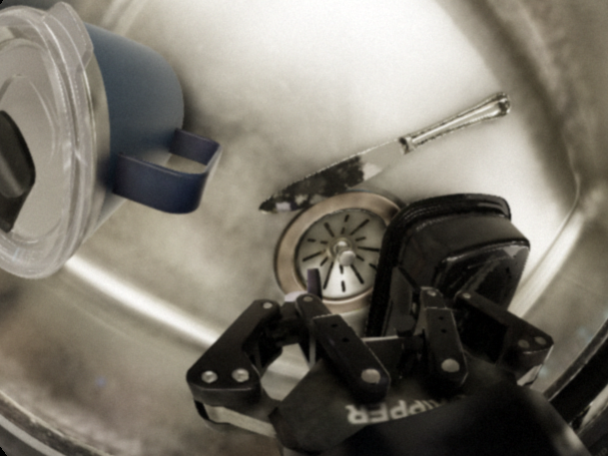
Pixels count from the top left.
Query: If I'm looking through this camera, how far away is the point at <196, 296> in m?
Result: Approximately 0.192 metres.
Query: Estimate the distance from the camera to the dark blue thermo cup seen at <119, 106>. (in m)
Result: Somewhere near 0.057 metres.
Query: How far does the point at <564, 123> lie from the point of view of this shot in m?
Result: That's 0.165 metres.
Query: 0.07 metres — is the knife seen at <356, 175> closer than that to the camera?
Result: no
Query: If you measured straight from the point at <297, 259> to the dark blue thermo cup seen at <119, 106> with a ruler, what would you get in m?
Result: ~0.165 metres
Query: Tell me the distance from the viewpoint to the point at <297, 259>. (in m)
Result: Estimated at 0.202 metres.
